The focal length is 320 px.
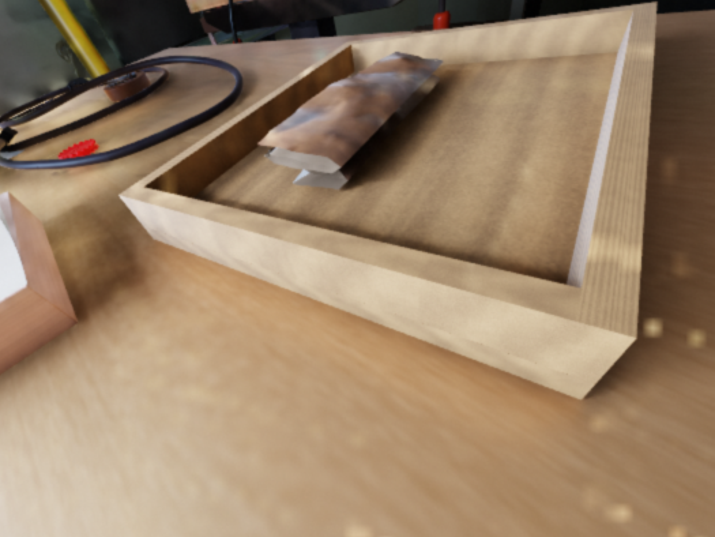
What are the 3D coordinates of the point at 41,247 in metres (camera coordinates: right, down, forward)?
(-0.158, -0.011, 0.139)

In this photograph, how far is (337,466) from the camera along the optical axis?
0.225 feet

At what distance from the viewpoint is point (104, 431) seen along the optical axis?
80mm

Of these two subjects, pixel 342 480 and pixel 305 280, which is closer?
pixel 342 480

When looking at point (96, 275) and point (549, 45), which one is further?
point (549, 45)

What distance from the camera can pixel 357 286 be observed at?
85 millimetres

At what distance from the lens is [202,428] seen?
0.254 feet

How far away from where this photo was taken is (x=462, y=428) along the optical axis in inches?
2.82

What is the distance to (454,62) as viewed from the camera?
213 millimetres

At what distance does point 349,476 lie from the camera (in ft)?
0.220

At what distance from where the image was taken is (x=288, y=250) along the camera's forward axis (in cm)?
8.9

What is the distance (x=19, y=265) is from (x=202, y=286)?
0.215ft

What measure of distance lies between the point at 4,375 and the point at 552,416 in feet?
0.557

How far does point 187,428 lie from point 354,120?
0.417 feet

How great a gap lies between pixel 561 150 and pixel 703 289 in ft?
0.205

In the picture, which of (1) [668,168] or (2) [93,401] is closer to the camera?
(2) [93,401]

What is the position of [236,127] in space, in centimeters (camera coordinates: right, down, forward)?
(-6.7, -7.4, 16.2)
